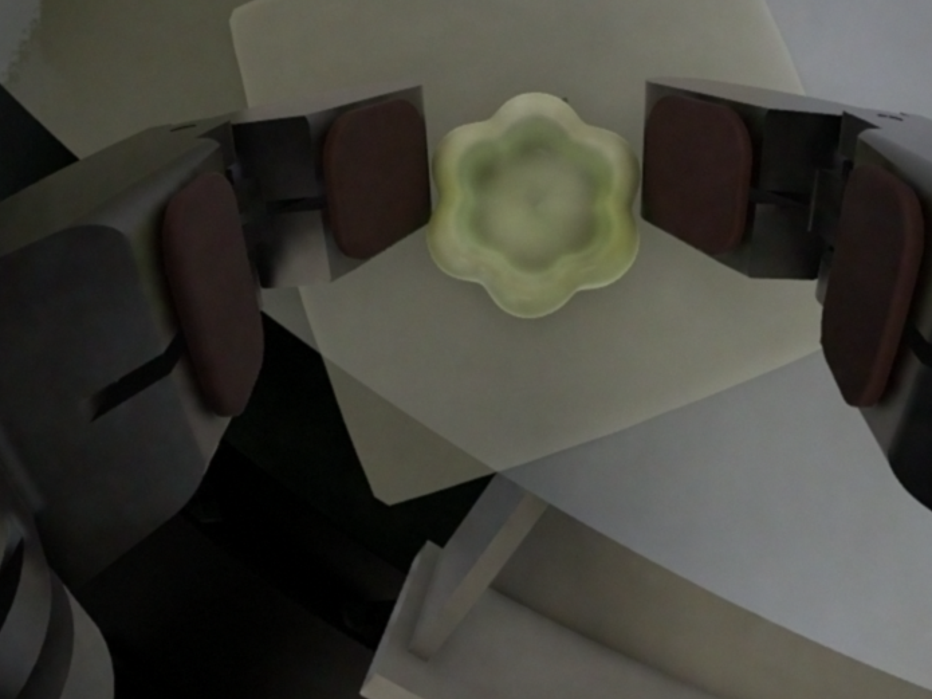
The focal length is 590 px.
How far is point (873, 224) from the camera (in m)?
0.064
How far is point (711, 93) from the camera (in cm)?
11.0
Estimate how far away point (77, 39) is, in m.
0.163
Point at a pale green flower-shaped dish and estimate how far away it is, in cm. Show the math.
Pixel: (504, 227)
Endpoints: (438, 143), (630, 266)
Apparent size = sqrt((630 - 438)**2 + (266 - 143)**2) = 228 px
Physical size ~ 5.1 cm
Depth = focal length * physical size / apparent size = 590 * 5.1 / 228 = 13.2 cm
